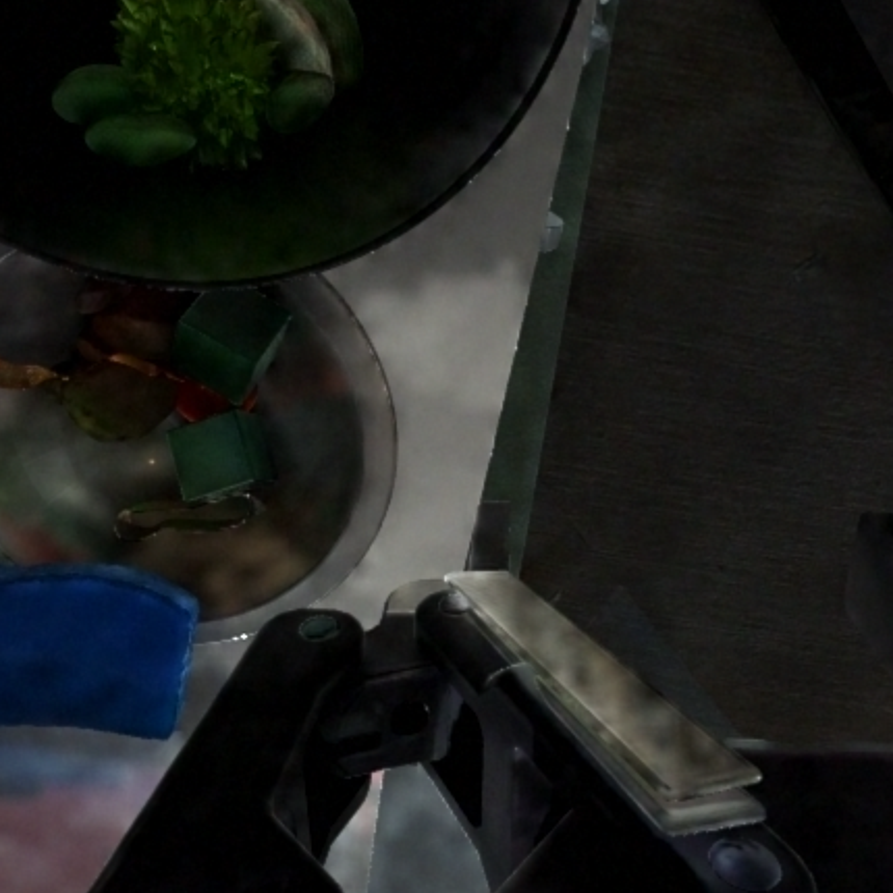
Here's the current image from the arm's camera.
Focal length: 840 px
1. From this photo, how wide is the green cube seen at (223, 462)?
0.038 m
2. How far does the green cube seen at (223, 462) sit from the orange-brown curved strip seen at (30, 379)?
0.071 m
